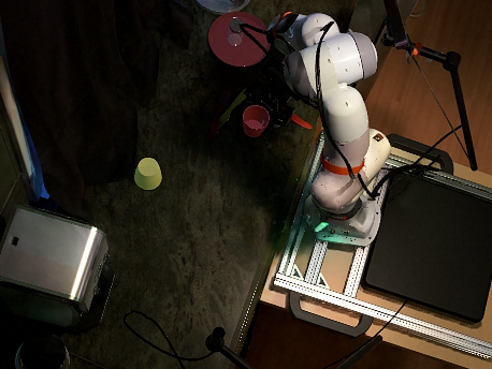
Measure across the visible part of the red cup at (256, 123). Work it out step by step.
True size ≈ 9.2 cm
Opposite edges: (256, 105), (256, 137)
Apparent size = 137 - 105 = 32 px
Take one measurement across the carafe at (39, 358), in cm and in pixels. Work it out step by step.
True size ≈ 12.9 cm
Opposite edges: (15, 358), (69, 358)
Apparent size = 69 - 15 = 54 px
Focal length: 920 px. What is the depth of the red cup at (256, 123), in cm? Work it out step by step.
Depth = focal length · true size / apparent size = 920 · 9.2 / 32 = 264.5 cm
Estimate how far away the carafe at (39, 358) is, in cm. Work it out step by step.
Depth = focal length · true size / apparent size = 920 · 12.9 / 54 = 219.8 cm
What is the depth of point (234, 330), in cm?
249.4
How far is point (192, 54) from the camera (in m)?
2.743
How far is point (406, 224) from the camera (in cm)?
269.0
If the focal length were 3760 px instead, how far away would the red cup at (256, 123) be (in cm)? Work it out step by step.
Depth = focal length · true size / apparent size = 3760 · 9.2 / 32 = 1081.0 cm
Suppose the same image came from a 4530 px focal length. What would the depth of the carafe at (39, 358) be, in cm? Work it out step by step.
Depth = focal length · true size / apparent size = 4530 · 12.9 / 54 = 1082.2 cm
